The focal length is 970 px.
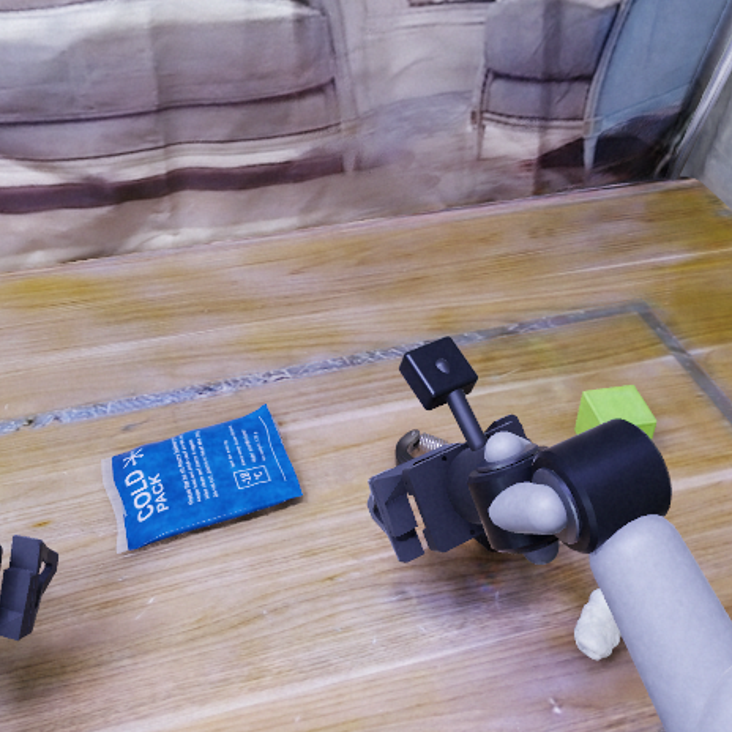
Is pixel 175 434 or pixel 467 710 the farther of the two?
pixel 175 434

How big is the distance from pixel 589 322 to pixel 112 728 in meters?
0.662

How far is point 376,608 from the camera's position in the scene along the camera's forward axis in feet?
2.590

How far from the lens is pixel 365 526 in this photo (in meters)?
0.857

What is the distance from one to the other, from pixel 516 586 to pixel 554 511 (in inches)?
11.82

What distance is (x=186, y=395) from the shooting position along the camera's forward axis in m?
0.986

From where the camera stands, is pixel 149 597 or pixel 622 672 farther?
pixel 149 597

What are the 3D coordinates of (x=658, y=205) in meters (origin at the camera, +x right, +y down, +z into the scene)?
(0.390, -0.213, 1.287)

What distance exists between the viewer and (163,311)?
42.99 inches

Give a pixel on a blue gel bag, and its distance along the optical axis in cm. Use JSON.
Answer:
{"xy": [174, 477], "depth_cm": 87.5}

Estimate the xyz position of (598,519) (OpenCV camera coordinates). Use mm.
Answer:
(126, 83, 516)

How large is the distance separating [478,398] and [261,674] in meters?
0.377

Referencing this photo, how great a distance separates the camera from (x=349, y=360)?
1.032 m

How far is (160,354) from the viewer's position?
1035mm

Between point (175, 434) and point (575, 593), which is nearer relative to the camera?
point (575, 593)

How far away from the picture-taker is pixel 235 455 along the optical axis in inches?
35.34

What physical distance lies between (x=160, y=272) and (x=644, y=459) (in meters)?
0.755

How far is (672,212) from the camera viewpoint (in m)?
1.275
